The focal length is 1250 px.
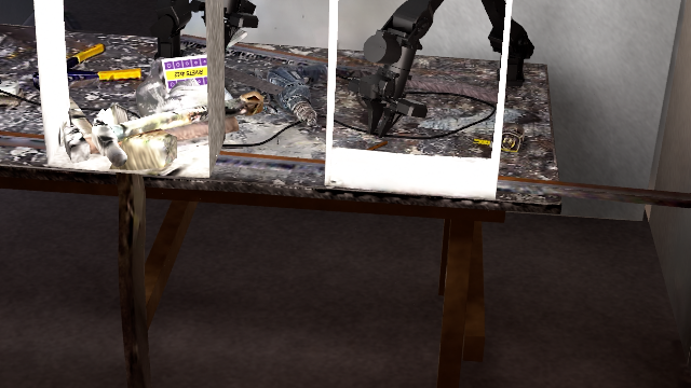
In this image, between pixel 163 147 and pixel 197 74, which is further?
pixel 197 74

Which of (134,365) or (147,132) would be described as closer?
(147,132)

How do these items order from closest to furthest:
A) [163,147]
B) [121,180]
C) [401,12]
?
[163,147], [121,180], [401,12]

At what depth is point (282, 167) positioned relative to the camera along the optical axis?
258.7 centimetres

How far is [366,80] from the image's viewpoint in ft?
8.550

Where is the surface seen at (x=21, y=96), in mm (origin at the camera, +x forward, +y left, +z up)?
(2854, 740, 223)

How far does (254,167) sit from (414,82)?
573 mm

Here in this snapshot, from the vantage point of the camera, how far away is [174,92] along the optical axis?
2728 mm

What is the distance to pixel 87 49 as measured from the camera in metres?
3.081

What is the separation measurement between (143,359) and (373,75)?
30.60 inches

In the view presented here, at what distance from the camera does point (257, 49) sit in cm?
313.5

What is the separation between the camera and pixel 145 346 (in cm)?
263.8

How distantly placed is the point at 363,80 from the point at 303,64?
19.90 inches

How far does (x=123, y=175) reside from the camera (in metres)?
2.396

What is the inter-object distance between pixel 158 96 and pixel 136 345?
54.3 cm

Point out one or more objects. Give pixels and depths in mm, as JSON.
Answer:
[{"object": "long metal strip", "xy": [649, 199], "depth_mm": 2509}, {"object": "grey power drill", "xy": [300, 102], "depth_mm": 2776}]

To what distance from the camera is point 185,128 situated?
2272 millimetres

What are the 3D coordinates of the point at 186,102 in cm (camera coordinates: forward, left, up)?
(272.4, 34.7, 19.9)
